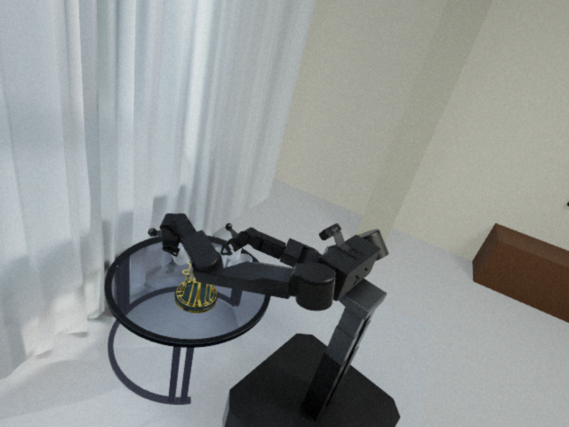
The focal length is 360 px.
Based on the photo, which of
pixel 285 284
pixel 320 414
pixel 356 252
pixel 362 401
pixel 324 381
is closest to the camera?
pixel 285 284

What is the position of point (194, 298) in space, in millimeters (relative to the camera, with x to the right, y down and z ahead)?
(-419, 394, 1648)

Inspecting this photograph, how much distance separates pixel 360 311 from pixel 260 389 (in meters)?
0.67

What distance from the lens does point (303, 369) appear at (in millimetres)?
1687

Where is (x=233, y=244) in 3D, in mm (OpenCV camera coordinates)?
(-250, 150, 1736)

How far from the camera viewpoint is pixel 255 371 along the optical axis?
161.8 centimetres

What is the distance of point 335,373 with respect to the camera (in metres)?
1.34

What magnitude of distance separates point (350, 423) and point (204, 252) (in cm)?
99.4

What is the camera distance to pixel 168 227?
1353mm

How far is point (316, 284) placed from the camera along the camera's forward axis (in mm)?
1056

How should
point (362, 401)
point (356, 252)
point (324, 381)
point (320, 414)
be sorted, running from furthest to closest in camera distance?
1. point (362, 401)
2. point (320, 414)
3. point (324, 381)
4. point (356, 252)

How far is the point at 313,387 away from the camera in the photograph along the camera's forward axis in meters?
1.44

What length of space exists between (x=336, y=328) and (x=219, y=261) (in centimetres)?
49.3

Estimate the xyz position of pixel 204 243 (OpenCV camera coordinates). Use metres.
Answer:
(-0.271, 0.101, 1.210)

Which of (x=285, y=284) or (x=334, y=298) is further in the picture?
(x=334, y=298)

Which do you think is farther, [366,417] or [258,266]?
[366,417]

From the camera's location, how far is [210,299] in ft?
5.36

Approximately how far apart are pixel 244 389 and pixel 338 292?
711 mm

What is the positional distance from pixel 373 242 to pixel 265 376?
0.80m

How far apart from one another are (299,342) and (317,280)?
897mm

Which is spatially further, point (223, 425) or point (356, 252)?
point (223, 425)

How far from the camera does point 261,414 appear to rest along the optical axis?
1.45 m

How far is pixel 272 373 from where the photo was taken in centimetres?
163.1
